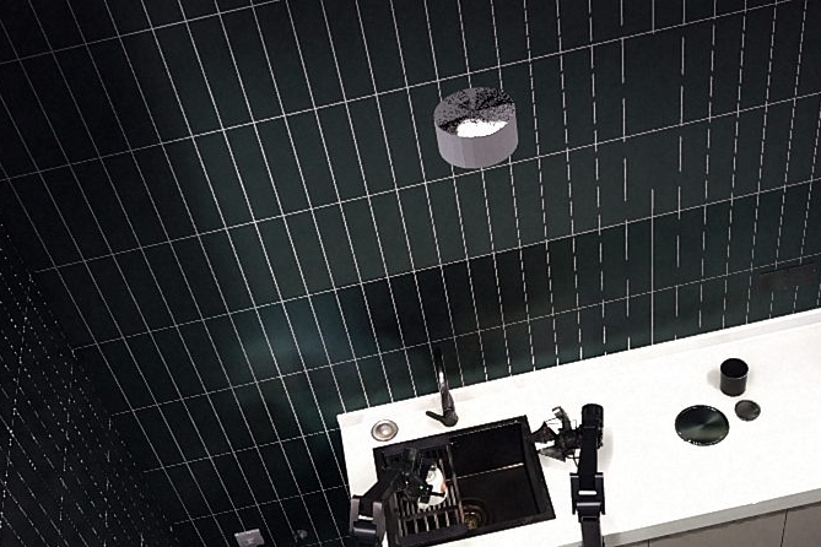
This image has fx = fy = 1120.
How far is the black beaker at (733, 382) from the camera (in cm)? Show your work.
Actual size: about 12.0 cm
Edge pixels: (732, 397), (735, 358)
Apparent size = sqrt((735 - 732)^2 + (397 - 358)^2) = 39 px
Depth = focal length * actual size / apparent size = 1120 * 12.0 / 39 = 344.6 cm
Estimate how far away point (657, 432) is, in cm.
342.0
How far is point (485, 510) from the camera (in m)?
3.577
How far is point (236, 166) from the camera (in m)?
2.829
